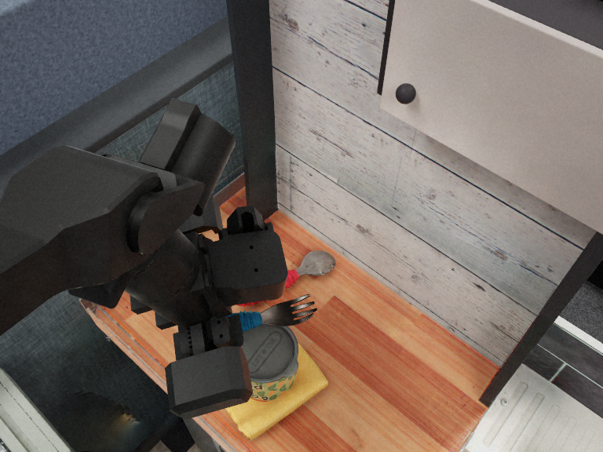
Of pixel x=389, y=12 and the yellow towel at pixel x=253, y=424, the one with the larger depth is the yellow towel at pixel x=253, y=424.
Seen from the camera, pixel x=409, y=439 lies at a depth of 57.2 cm.
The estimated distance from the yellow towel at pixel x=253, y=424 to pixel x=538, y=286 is 29.7 cm.
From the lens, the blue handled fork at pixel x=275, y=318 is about 55.5 cm away.
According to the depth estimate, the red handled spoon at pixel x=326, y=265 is 68.0 cm from the camera.
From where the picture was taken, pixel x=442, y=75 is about 35.9 cm away.
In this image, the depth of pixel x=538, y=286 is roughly 49.4 cm.
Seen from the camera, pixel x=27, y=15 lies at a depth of 49.2 cm.
